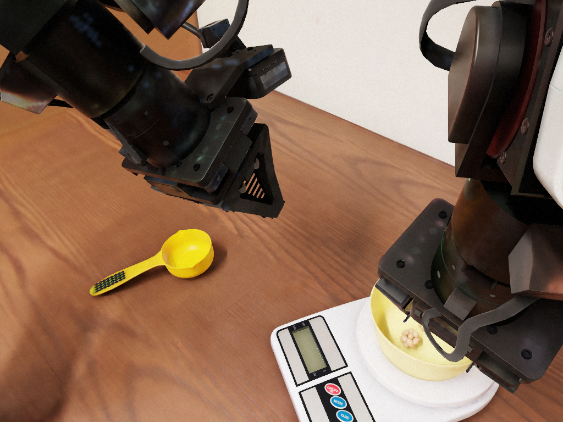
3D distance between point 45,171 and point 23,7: 621 millimetres
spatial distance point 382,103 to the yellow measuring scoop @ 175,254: 440 millimetres
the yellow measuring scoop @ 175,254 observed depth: 619 millimetres
